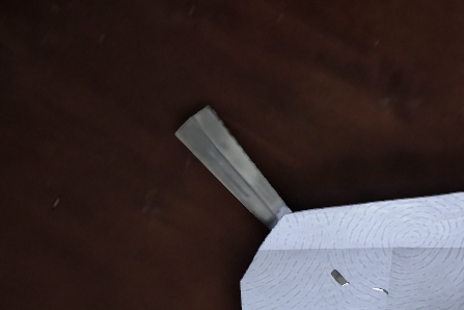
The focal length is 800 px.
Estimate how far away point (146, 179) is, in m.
0.34
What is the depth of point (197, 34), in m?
0.31
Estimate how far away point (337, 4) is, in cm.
30.8
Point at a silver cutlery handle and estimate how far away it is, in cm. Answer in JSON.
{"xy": [198, 136], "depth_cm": 32.5}
